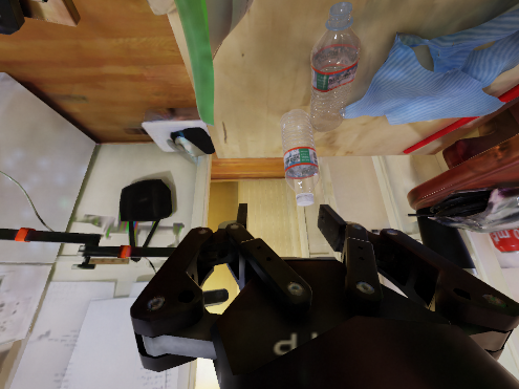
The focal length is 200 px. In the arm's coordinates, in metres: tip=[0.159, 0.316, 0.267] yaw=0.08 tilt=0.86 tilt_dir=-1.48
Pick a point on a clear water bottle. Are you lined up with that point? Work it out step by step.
Clear water bottle: at (292, 125)
Going straight down, the gripper lands at: (269, 29)
Gap right in the image ≈ 0.059 m
Gap up in the image ≈ -0.143 m
Image right, in the arm's axes = (cos(yaw), sin(yaw)) = (cos(0.08), sin(0.08)) = (0.997, 0.080)
Image up, in the arm's axes = (-sin(yaw), cos(yaw)) = (-0.080, 0.997)
Move = gap right * image right + gap up * image up = 0.059 * (0.997, 0.080) + (-0.143) * (-0.080, 0.997) = (0.070, -0.138) m
New position = tip + move = (0.159, 0.316) + (0.070, -0.138) = (0.229, 0.178) m
Length of the move = sqrt(0.070^2 + (-0.138)^2) = 0.155 m
Lined up (within 0.02 m)? 0.155 >= 0.02, so no
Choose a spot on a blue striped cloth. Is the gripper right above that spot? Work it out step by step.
Blue striped cloth: at (401, 102)
Going straight down, the gripper lands at: (269, 29)
Gap right in the image ≈ 0.259 m
Gap up in the image ≈ -0.102 m
Image right, in the arm's axes = (cos(yaw), sin(yaw)) = (cos(0.08), sin(0.08)) = (0.997, 0.080)
Image up, in the arm's axes = (-sin(yaw), cos(yaw)) = (-0.080, 0.997)
Move = gap right * image right + gap up * image up = 0.259 * (0.997, 0.080) + (-0.102) * (-0.080, 0.997) = (0.266, -0.081) m
New position = tip + move = (0.159, 0.316) + (0.266, -0.081) = (0.425, 0.235) m
Length of the move = sqrt(0.266^2 + (-0.081)^2) = 0.278 m
Lined up (within 0.02 m)? 0.278 >= 0.02, so no
